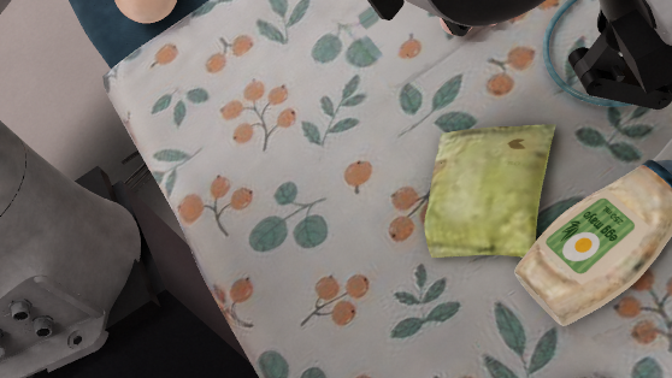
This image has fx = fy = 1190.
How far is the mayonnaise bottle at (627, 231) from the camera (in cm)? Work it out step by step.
Real size ~ 6.5 cm
Edge pixels: (594, 192), (653, 260)
Size in pixels = sqrt((653 - 594)**2 + (260 - 192)**2) = 90 px
Distance from the camera = focal length * real size / size in pixels = 1190 * 6.5 / 90 = 85.9 cm
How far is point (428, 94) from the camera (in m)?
0.99
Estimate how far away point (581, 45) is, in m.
0.96
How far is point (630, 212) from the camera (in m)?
0.82
